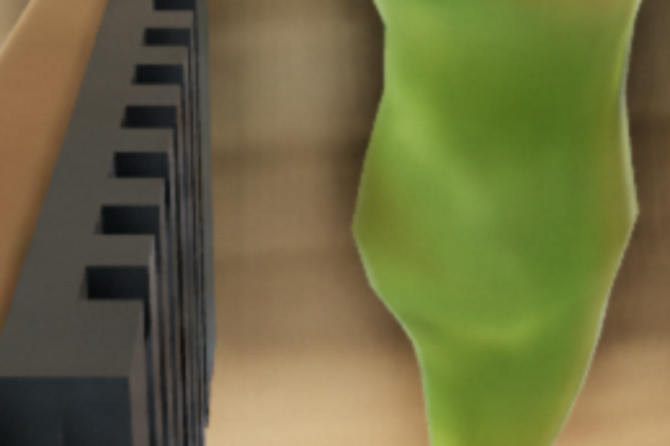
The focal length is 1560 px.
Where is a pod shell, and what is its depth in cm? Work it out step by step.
Pixel: (485, 125)
Endpoints: (361, 180), (636, 207)
Apparent span = sqrt((636 - 361)^2 + (207 - 180)^2) = 276 px
Physical span ≈ 1.6 cm
Depth = focal length * physical span / apparent span = 1560 * 1.6 / 276 = 9.0 cm
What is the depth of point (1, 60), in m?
0.065
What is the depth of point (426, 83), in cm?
8.6
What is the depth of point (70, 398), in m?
0.044
